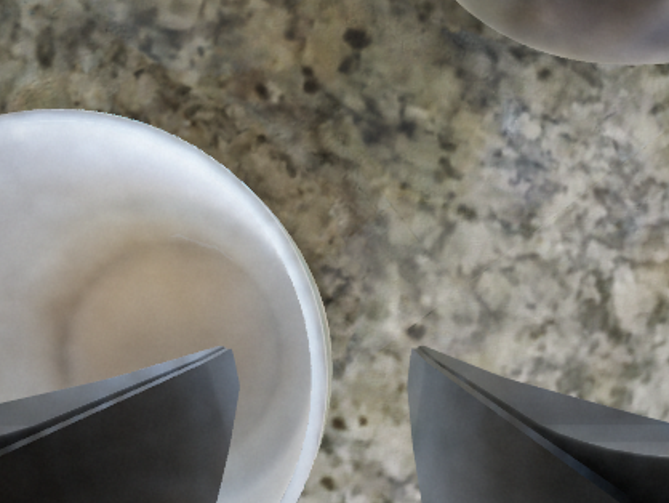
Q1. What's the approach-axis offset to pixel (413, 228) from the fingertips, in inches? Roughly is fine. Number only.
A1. 4

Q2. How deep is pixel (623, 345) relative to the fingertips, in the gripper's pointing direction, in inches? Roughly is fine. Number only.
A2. 3

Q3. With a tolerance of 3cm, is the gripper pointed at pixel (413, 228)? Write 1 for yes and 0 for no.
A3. 0

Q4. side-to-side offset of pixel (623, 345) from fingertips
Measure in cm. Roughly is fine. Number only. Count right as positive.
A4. 11

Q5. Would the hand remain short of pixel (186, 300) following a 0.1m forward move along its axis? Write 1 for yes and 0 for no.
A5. 0

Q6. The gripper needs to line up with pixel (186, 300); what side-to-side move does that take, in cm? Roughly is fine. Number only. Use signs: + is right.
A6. -5

